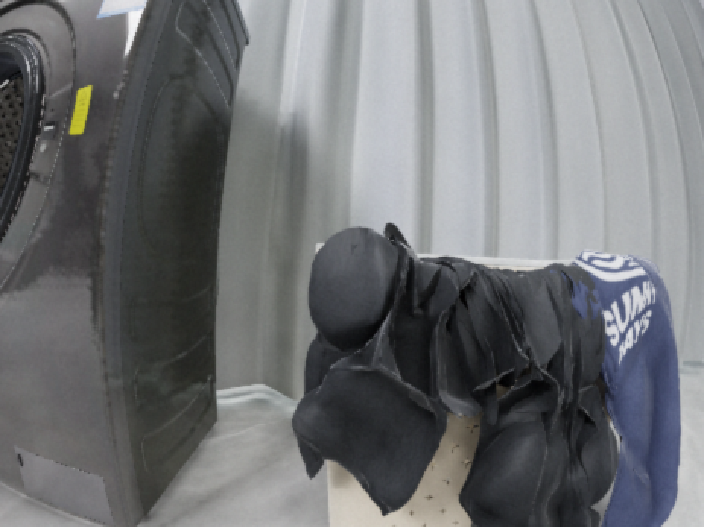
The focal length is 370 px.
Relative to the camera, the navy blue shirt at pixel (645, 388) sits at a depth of 27.9 centimetres.
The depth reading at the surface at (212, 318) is 63.9 centimetres.
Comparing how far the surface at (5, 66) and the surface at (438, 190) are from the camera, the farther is the surface at (438, 190).
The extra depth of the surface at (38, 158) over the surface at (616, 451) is 4.3 centimetres.
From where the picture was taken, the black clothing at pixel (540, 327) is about 28.2 centimetres away.
